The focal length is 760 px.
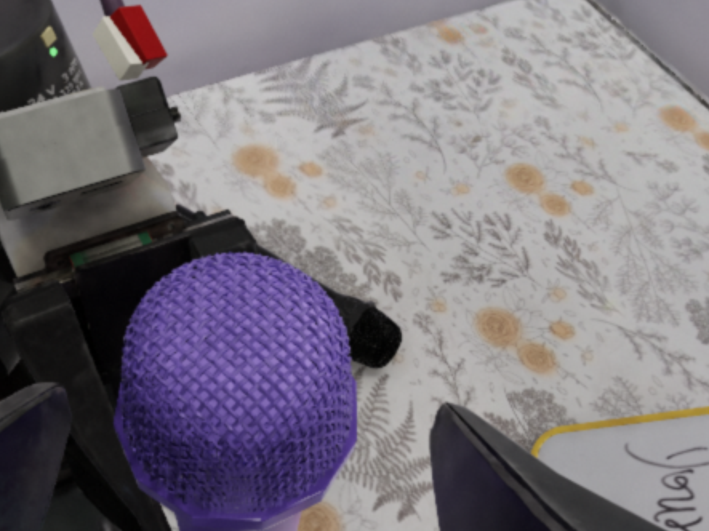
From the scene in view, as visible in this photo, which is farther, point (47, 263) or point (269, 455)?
point (47, 263)

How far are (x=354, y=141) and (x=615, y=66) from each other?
0.326 metres

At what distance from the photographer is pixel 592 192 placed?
2.568ft

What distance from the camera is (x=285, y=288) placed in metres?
0.136

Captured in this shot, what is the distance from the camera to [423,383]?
2.060 feet

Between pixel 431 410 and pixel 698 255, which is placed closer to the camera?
pixel 431 410

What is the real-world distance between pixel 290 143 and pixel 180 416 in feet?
2.191

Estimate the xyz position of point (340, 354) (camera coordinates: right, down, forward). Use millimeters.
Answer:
(-3, 15, 133)

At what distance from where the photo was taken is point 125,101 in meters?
0.219

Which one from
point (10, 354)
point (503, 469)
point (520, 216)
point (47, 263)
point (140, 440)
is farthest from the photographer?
point (520, 216)

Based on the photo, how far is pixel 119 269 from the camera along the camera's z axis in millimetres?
248

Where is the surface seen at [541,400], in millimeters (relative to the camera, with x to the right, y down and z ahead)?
(148, 109, 634)

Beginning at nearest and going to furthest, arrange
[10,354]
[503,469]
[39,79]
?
[503,469]
[39,79]
[10,354]

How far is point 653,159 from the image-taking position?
0.822 meters

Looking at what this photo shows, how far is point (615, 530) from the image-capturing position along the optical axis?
88 millimetres

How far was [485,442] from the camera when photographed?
0.119m

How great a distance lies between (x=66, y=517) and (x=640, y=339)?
0.490 metres

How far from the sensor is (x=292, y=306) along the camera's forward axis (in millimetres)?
133

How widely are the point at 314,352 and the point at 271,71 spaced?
74.4cm

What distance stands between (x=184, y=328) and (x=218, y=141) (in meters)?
0.656

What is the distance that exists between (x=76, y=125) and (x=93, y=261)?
5.5 centimetres

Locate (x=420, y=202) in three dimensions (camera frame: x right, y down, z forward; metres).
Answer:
(0.060, -0.060, 0.746)

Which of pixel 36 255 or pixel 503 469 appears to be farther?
pixel 36 255
